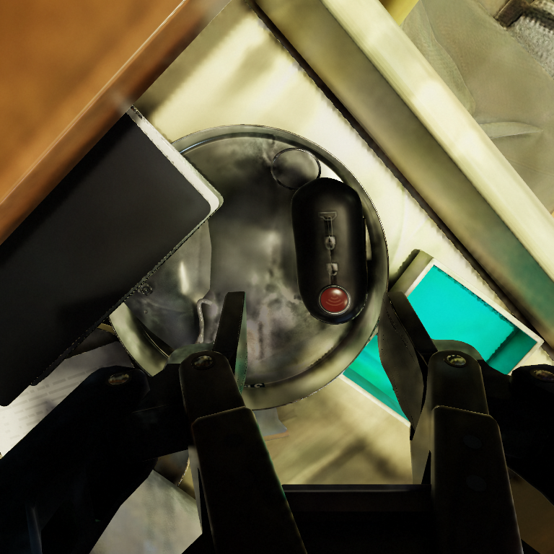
how far away is the spot at x=32, y=516 from the car key fob seen at x=325, y=267
(1) 14 cm
(2) 9 cm
Answer:
(1)
How far off is the car key fob seen at x=325, y=267 from whoever took this picture?
(1) 36 cm
(2) 19 cm
Answer:
(2)
Would you say the spot at x=32, y=516 is behind the spot at x=529, y=363, depth-wise, from the camera's view?
(1) Yes
(2) No
Answer:
(2)
